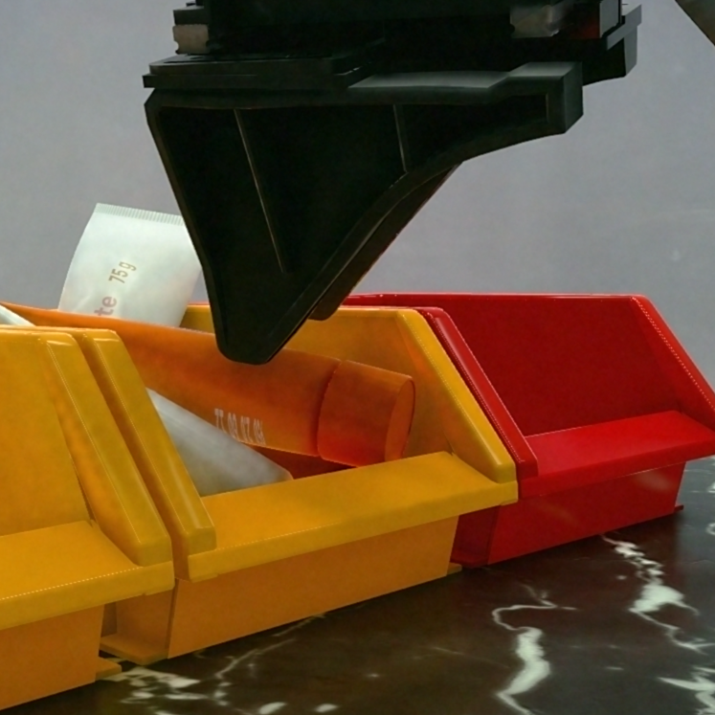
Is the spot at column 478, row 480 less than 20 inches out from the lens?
Yes.

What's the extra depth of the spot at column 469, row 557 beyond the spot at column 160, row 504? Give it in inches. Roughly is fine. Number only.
4

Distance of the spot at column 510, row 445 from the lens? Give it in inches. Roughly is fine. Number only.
14

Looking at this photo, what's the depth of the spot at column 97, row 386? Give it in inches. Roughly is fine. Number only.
11

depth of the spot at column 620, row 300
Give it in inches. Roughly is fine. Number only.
18

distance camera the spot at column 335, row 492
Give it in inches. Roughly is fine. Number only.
13

